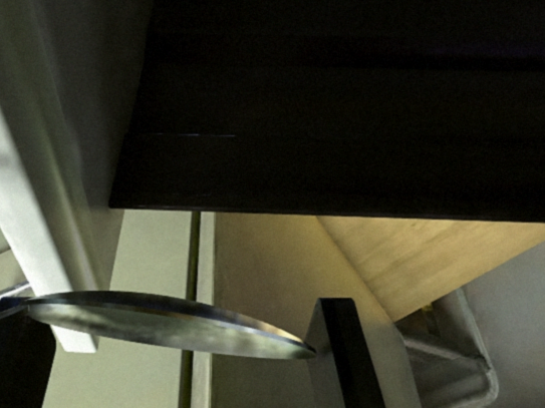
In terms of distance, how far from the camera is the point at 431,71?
1.072 ft

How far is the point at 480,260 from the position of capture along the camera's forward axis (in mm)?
782

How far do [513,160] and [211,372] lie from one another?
0.209 meters

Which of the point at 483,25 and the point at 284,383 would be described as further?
the point at 284,383

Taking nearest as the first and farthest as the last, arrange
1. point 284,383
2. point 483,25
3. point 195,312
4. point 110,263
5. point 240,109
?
point 195,312, point 110,263, point 240,109, point 483,25, point 284,383

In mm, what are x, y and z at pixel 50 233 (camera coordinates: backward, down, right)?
(-134, 9, -69)

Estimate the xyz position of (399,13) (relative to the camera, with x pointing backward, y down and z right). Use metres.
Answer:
(-0.358, -0.141, 0.091)

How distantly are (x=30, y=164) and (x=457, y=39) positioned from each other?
1.015ft

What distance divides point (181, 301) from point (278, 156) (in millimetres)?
170

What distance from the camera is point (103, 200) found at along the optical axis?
202mm

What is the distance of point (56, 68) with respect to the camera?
13.4 cm

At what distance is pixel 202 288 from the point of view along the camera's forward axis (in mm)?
330

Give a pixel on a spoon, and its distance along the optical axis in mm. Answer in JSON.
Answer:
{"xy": [105, 309], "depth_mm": 95}

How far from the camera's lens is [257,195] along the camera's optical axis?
226 millimetres

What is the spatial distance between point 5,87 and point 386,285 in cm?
78.8

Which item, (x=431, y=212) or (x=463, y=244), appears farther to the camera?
(x=463, y=244)

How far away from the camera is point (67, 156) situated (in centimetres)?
14.7

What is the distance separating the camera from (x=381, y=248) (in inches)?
29.28
